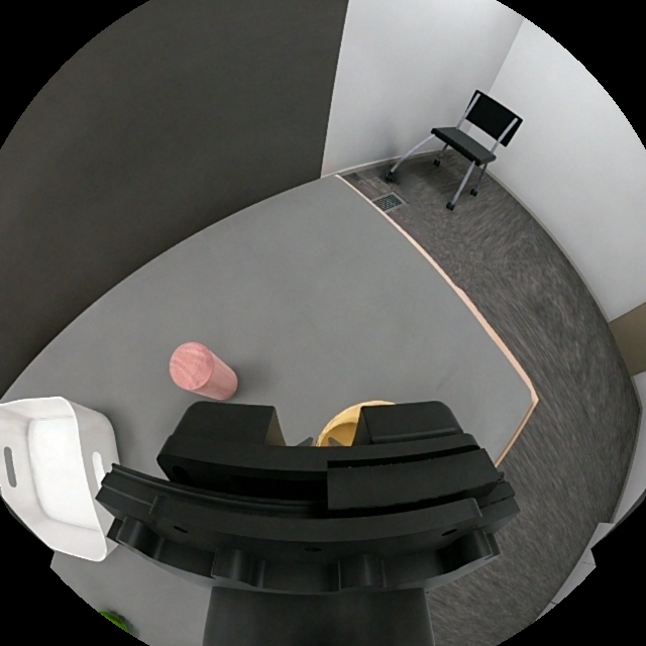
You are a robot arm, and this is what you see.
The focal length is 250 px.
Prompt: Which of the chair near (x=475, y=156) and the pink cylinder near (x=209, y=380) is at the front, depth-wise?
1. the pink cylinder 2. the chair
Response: 1

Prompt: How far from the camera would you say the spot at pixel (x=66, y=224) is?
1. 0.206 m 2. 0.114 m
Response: 1

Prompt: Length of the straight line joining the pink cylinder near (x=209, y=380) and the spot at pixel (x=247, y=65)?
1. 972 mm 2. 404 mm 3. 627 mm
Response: 2

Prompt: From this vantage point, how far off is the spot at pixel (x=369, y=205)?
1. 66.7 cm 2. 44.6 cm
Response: 2

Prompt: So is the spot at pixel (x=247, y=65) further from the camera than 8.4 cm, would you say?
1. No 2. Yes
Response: 2

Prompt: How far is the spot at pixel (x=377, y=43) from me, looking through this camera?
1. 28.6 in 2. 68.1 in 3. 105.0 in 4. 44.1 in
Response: 1

